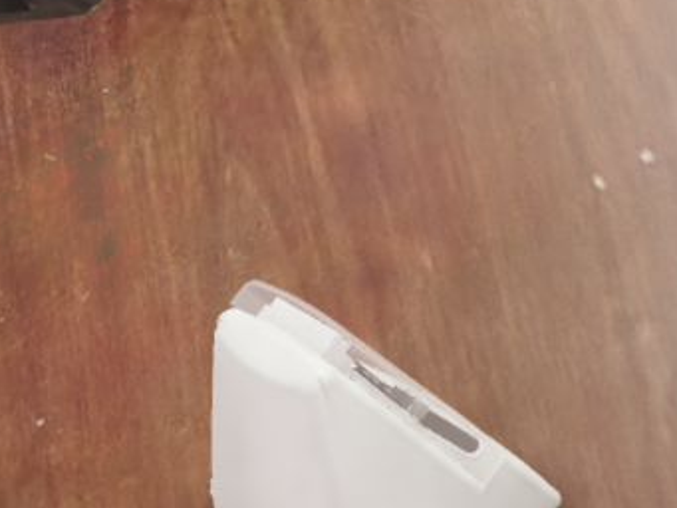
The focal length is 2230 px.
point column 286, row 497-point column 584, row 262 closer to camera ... point column 286, row 497
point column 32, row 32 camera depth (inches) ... 40.6
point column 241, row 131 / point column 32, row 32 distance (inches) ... 4.7
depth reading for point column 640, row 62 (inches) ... 38.0
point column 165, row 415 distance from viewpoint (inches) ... 36.5
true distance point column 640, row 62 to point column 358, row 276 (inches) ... 6.1
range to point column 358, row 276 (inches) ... 37.0
